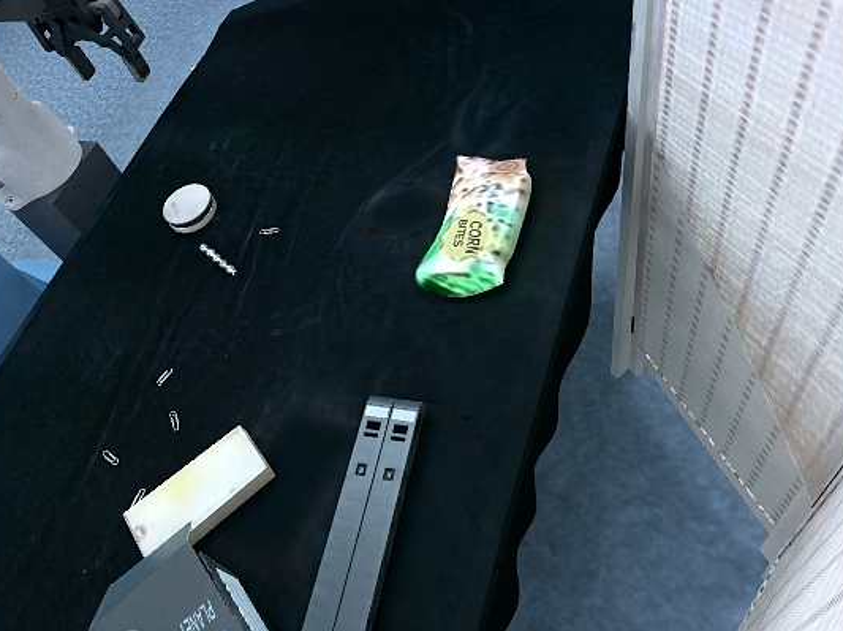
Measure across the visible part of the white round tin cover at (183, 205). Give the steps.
Real size ≈ 7.1 cm
Endpoints: (169, 221), (203, 186)
Size in pixels = √((203 - 169)² + (221 - 186)²) = 49 px
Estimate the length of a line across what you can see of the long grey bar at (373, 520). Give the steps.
Real size ≈ 6.2 cm
Endpoints: (335, 509), (396, 527)
Size in pixels = √((396 - 335)² + (527 - 509)²) = 64 px
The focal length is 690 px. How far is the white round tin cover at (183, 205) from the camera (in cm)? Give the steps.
Distance = focal length · real size / size in pixels = 690 · 7.1 / 49 = 100.0 cm
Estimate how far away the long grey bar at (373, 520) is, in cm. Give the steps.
Distance = focal length · real size / size in pixels = 690 · 6.2 / 64 = 66.8 cm
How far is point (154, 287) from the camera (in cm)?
94.4
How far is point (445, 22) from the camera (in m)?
1.08
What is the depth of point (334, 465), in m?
0.72
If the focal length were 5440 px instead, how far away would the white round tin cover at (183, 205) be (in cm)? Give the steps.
Distance = focal length · real size / size in pixels = 5440 · 7.1 / 49 = 788.2 cm
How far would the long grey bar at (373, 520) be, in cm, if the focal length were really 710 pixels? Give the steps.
Distance = focal length · real size / size in pixels = 710 · 6.2 / 64 = 68.8 cm
